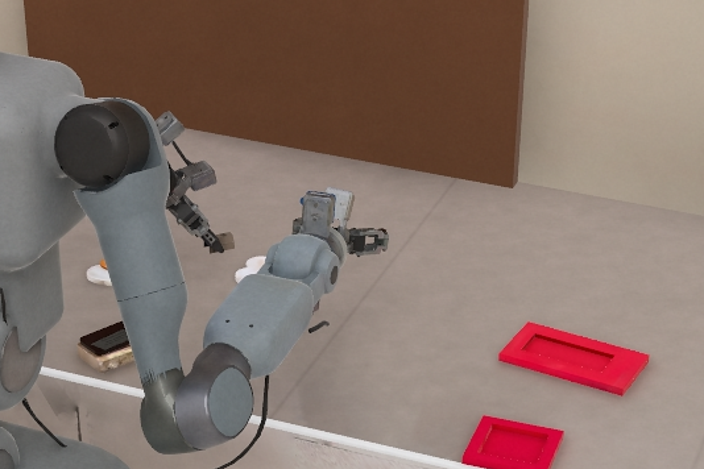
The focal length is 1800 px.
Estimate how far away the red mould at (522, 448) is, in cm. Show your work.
True span: about 12.2 cm
Edge pixels: (470, 438), (554, 455)
Span in the image = sqrt((554 - 470)^2 + (455 - 438)^2) = 86 px
Distance from the camera = focal length * true span / span in the image = 1800 * 12.2 / 86 = 255.3 cm
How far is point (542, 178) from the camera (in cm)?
327.6
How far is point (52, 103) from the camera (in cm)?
218.6
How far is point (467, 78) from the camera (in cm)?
320.2
